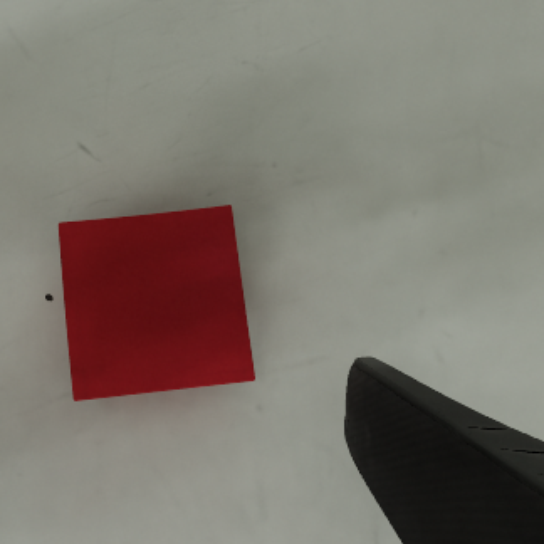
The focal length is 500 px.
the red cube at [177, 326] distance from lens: 0.135 m.
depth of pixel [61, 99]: 0.185 m.
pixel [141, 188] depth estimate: 0.188 m.
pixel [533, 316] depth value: 0.221 m.
